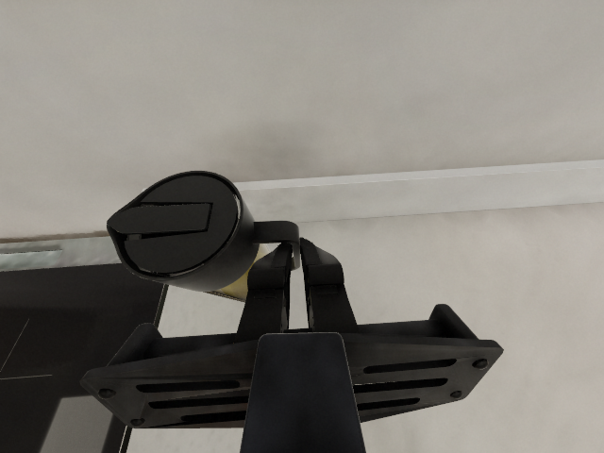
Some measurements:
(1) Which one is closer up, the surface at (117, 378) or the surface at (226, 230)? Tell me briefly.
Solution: Looks like the surface at (117, 378).
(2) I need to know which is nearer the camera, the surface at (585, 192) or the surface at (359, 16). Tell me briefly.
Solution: That's the surface at (359, 16).
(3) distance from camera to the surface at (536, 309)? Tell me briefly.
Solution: That's 27.6 centimeters.
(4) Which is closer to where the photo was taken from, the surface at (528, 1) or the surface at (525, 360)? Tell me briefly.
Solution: the surface at (528, 1)
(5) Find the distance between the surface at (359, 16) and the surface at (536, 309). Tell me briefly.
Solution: Just about 43.5 centimeters.
